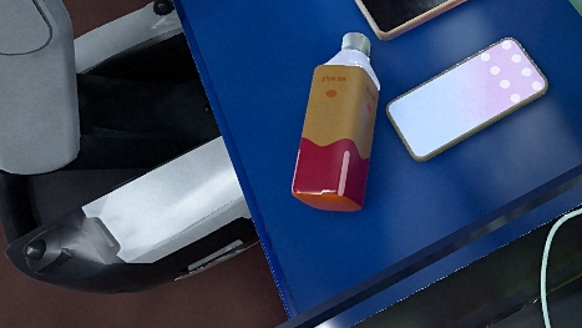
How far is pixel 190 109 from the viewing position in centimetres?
116.9

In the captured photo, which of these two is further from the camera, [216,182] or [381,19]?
[216,182]

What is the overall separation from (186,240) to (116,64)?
17.67 inches

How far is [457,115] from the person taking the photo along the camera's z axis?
0.434 metres

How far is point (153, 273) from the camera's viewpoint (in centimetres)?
108.1

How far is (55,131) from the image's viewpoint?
0.926 m

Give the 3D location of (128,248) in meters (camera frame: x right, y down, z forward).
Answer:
(-0.301, 0.168, 1.018)

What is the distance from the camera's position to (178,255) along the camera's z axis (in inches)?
41.09

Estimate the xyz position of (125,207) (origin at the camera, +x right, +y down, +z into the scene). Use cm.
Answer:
(-31.0, 8.6, 102.7)

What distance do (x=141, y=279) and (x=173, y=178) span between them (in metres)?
0.247

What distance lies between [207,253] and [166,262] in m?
0.082

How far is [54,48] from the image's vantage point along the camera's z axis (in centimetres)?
76.7

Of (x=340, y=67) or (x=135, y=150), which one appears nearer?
(x=340, y=67)

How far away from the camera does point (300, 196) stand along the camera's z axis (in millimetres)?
419

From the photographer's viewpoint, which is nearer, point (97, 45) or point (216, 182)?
point (216, 182)

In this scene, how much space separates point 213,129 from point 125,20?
0.339 meters

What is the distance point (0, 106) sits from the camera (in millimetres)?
838
